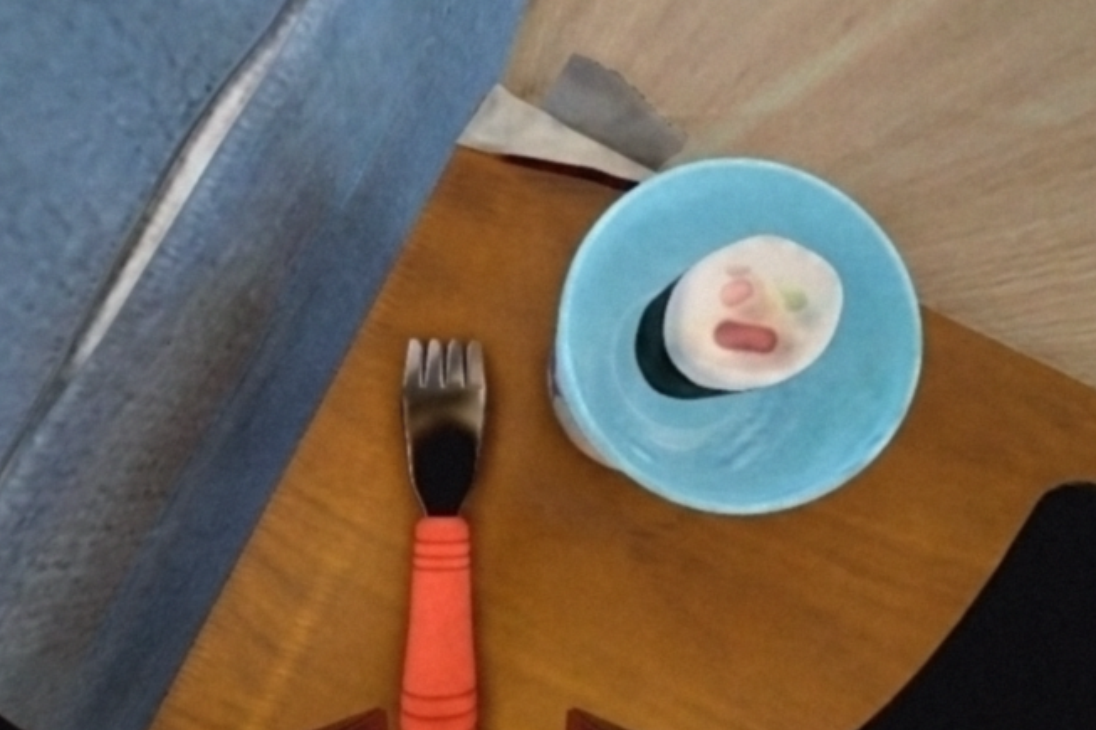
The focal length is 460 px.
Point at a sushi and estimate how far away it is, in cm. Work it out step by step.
Pixel: (720, 344)
Edges: (704, 258), (768, 385)
Span in pixels = sqrt((768 - 704)^2 + (385 - 258)^2) = 142 px
True span ≈ 2.8 cm
Depth = focal length * true span / span in pixels = 460 * 2.8 / 142 = 9.1 cm
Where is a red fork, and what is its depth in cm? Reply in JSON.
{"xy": [442, 729], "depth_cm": 13.4}
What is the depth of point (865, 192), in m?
0.133
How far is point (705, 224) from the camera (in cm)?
11.6
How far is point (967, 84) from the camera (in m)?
0.098
